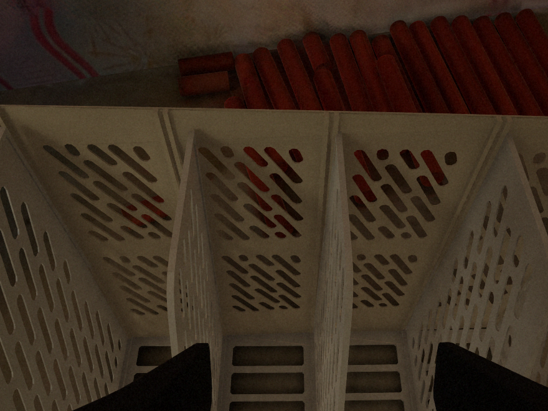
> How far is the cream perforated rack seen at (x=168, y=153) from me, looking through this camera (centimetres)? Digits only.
27.0
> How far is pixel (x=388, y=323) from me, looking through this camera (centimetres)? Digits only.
44.8
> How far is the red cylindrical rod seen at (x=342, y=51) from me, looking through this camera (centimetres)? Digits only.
66.8
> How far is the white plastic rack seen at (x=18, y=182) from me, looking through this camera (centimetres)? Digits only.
27.0
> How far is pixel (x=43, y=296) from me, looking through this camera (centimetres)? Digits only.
29.6
